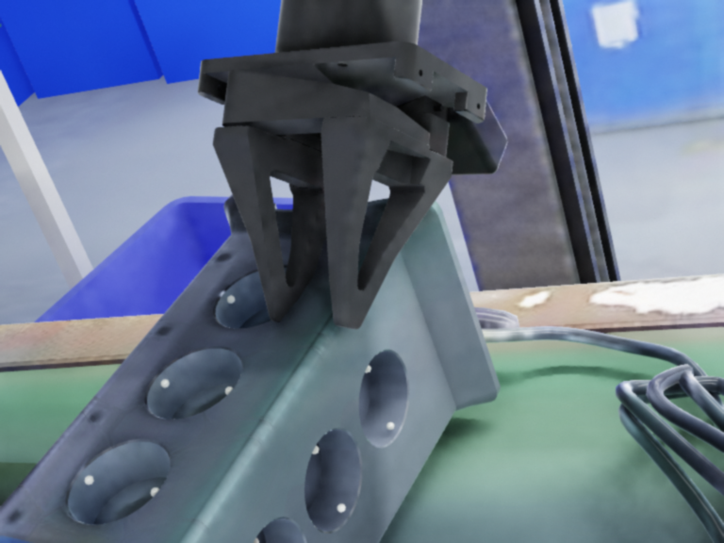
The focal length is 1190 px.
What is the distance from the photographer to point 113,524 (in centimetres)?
41.1

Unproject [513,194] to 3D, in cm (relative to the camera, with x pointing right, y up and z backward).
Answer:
(13.5, 6.9, -106.7)

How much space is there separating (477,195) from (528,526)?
1.985 ft

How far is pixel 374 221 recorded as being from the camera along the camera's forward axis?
50.6 cm

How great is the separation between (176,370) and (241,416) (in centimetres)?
5.5

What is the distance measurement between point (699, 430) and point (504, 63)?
0.590 m

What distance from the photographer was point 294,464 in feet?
1.448

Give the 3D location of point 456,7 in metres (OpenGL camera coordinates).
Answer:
(0.078, 0.218, -0.982)

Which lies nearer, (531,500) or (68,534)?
(68,534)

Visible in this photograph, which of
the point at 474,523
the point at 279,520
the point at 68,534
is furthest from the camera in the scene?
the point at 474,523

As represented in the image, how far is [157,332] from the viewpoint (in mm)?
498

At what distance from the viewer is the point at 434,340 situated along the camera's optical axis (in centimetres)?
52.9

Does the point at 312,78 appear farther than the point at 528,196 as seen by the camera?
No

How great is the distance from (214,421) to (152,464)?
0.033 meters

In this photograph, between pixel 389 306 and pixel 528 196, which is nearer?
pixel 389 306

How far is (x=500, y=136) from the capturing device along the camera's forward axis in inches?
21.69

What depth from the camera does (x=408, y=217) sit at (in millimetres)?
471

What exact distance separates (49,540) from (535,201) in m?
0.717

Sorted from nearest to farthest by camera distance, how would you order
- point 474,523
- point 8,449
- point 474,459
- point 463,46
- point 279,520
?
point 279,520
point 474,523
point 474,459
point 8,449
point 463,46

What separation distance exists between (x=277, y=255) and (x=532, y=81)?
1.902 ft

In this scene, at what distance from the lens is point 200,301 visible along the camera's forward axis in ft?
1.660

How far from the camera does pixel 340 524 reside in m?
0.471

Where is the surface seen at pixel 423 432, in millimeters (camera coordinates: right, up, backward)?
(27, -71, -525)
